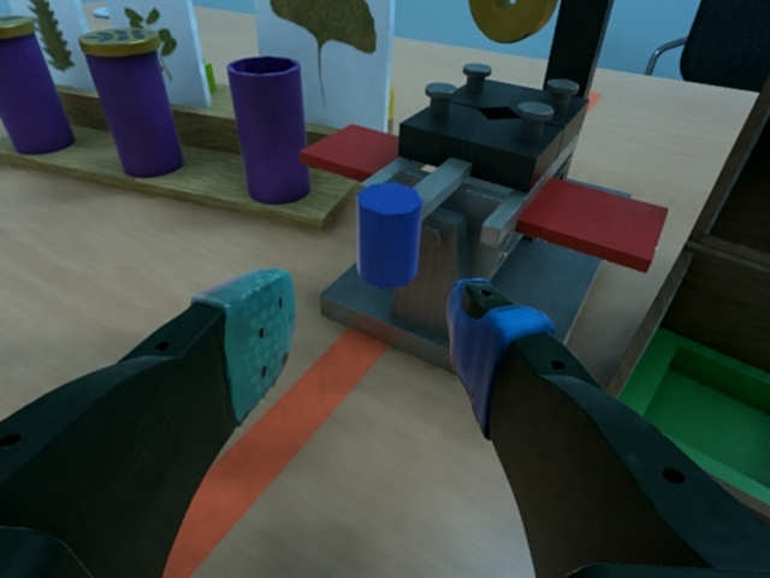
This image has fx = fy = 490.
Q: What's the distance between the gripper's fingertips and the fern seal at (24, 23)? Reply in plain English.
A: The straight-line distance between the gripper tips and the fern seal at (24, 23) is 31.0 cm.
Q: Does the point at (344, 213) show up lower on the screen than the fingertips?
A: No.
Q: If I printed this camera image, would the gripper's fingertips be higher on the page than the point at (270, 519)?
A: Yes.
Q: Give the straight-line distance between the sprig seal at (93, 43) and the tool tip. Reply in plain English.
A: The Euclidean distance from the gripper fingertips to the sprig seal at (93, 43) is 23.5 cm.
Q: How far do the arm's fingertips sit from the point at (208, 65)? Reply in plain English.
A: The point at (208, 65) sits 30.1 cm from the gripper's fingertips.
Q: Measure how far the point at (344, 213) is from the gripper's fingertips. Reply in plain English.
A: The Euclidean distance from the gripper fingertips to the point at (344, 213) is 17.6 cm.
